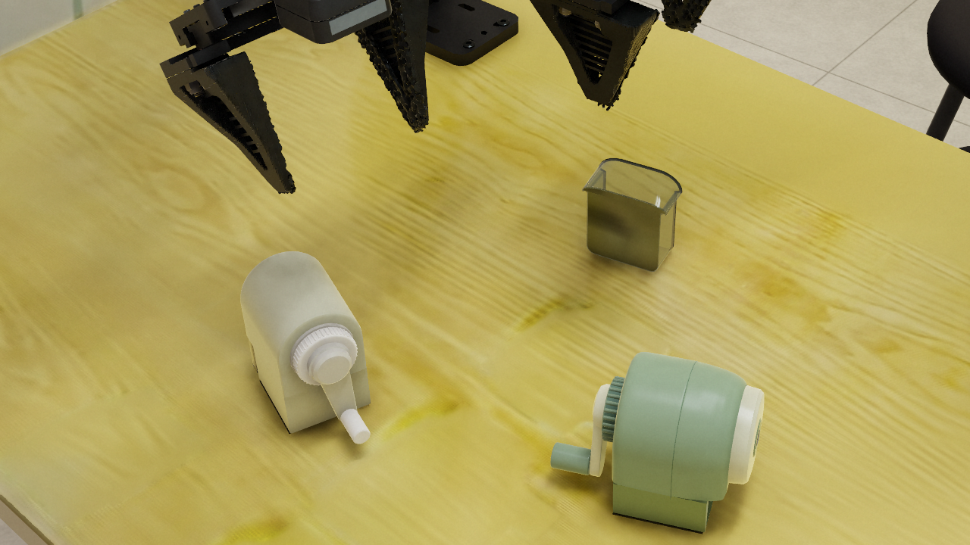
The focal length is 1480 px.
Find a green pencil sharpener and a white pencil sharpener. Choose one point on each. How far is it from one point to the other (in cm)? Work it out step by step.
Green pencil sharpener: pixel (683, 425), depth ≈ 70.9 cm
White pencil sharpener: pixel (303, 308), depth ≈ 77.0 cm
Difference across the image ≈ 19.7 cm
Depth difference = 77.0 - 70.9 = 6.1 cm
Distance = √(difference across the image² + depth difference²) = √(19.7² + 6.1²) = 20.6 cm
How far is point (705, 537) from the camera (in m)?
0.744
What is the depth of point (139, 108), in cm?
105.9
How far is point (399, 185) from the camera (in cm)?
97.7
